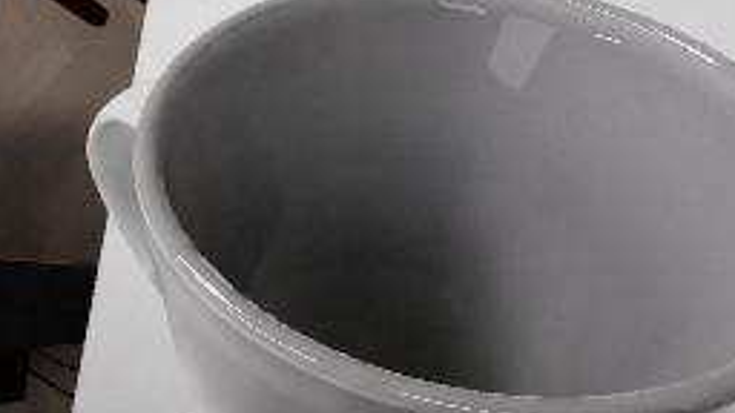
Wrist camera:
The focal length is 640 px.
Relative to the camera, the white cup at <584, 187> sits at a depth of 12.7 cm.
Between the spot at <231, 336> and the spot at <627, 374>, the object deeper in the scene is the spot at <627, 374>.
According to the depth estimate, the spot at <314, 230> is 14.5 cm from the camera.
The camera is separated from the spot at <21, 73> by 126.8 cm.
